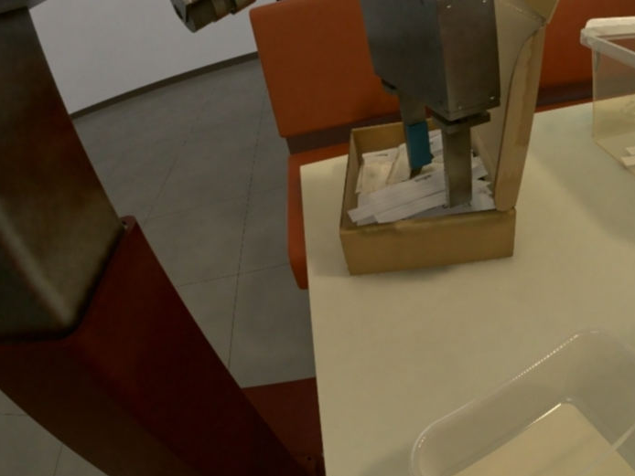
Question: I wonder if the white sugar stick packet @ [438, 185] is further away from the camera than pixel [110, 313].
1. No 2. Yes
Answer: 2

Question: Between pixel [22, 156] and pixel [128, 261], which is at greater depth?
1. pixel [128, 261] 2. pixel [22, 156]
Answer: 1

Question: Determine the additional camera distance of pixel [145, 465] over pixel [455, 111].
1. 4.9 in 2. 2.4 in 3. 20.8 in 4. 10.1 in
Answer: 2

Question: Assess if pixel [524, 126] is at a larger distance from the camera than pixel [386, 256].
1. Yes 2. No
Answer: 2

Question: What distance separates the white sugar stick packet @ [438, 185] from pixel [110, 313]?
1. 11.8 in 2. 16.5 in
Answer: 1

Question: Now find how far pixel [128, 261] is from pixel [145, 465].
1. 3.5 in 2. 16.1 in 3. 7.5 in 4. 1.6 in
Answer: 3

